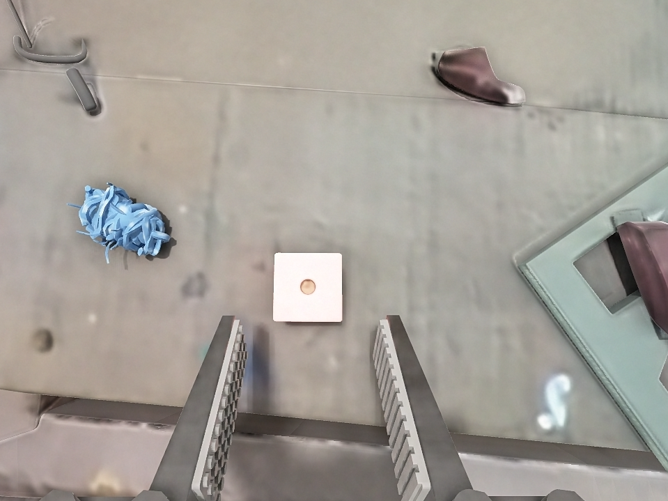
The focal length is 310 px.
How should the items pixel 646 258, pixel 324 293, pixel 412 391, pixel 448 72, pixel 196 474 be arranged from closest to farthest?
pixel 196 474 → pixel 412 391 → pixel 324 293 → pixel 646 258 → pixel 448 72

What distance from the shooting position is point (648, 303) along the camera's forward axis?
165mm

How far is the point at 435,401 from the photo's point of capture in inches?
3.66

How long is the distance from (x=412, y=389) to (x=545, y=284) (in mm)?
110

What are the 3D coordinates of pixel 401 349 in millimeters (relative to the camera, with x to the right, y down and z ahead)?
(22, 34, 107)

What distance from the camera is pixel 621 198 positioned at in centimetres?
17.7

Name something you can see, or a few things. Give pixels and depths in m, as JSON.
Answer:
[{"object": "curved purple scrap", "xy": [649, 250], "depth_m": 0.159}, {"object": "pink block", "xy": [306, 281], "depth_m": 0.139}, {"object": "small curved mauve scrap", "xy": [467, 68], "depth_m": 0.182}]

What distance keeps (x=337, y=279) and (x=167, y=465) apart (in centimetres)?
8.5

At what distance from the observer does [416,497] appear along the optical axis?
0.080 m

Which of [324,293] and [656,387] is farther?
[656,387]

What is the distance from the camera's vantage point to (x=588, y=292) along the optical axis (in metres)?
0.167

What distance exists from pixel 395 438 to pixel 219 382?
0.057 metres

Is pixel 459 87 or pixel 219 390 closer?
pixel 219 390

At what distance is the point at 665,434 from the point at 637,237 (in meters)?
0.093

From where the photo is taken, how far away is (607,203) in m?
0.182

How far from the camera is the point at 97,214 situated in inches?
5.58

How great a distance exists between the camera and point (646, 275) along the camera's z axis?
0.535 feet

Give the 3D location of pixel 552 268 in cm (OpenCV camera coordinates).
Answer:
(10.8, 1.0, 16.7)
